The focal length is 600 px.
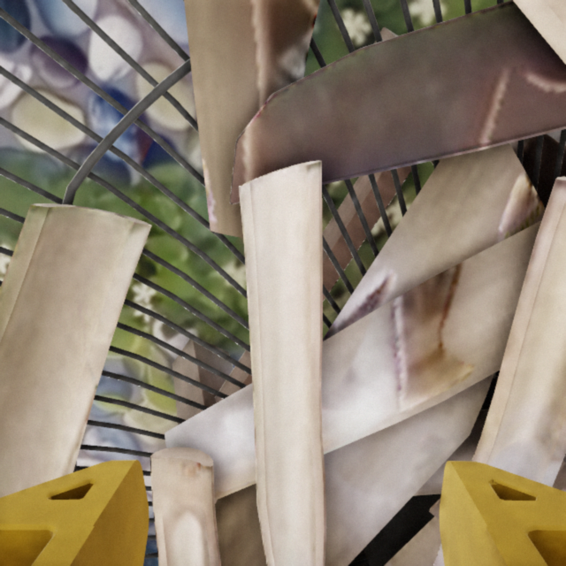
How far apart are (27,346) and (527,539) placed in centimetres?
13.4

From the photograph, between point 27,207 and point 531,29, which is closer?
point 531,29

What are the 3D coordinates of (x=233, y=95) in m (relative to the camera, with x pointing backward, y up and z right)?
(-0.151, 0.047, -0.012)

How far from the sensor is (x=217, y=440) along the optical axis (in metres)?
0.178

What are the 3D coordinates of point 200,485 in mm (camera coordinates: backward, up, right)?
(-170, -57, -23)

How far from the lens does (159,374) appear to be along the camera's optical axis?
0.480 metres

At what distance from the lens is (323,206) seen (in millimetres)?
436

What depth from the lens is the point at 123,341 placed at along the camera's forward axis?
473mm

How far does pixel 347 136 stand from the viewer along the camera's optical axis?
5.86 inches

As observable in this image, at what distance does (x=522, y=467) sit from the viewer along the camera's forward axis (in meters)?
0.167

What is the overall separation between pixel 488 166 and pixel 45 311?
0.406 ft

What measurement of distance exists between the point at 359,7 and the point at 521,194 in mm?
284

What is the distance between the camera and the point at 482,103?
0.143 meters

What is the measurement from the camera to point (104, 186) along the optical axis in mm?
163

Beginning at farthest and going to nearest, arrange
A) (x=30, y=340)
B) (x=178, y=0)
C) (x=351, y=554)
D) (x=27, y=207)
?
1. (x=27, y=207)
2. (x=178, y=0)
3. (x=351, y=554)
4. (x=30, y=340)

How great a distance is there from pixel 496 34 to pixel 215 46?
6.6cm

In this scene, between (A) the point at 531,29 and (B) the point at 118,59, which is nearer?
(A) the point at 531,29
